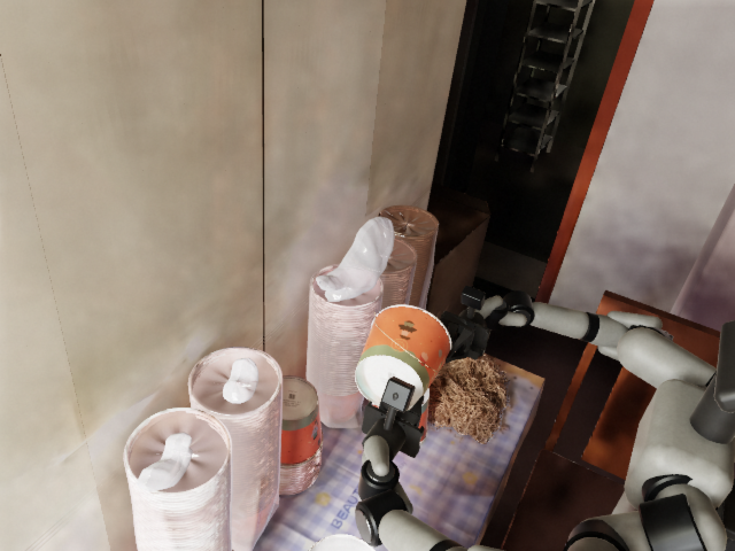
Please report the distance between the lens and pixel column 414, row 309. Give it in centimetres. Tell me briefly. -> Maybe 116.1cm.
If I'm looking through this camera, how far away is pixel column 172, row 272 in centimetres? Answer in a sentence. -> It's 101.2cm away.
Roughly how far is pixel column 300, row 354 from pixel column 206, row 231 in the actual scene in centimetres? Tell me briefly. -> Straight line: 62.5cm.
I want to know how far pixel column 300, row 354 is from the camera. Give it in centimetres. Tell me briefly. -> Looks like 160.1cm.
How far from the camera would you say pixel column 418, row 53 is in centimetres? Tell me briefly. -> Roughly 157.3cm from the viewpoint.
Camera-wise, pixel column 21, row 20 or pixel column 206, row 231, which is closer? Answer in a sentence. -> Pixel column 21, row 20 is closest.
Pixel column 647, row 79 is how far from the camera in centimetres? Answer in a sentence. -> I'd estimate 246.6cm.
